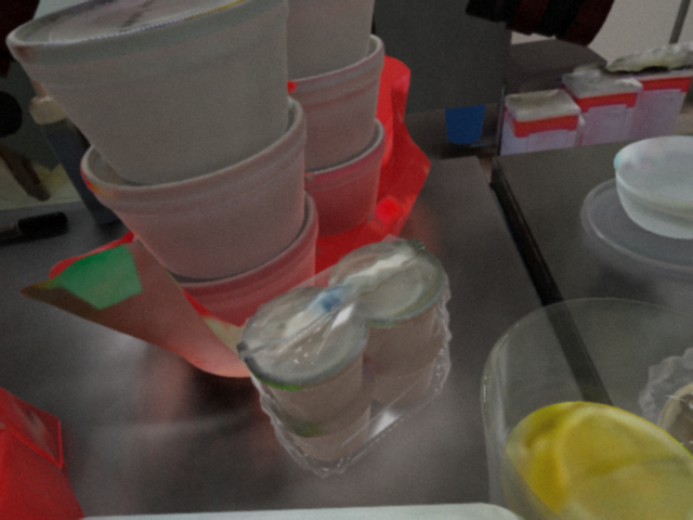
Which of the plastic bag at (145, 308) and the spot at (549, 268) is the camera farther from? the spot at (549, 268)
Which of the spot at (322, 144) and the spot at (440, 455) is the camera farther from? the spot at (322, 144)
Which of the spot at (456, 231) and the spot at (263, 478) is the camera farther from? the spot at (456, 231)
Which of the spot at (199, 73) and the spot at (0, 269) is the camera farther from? the spot at (0, 269)
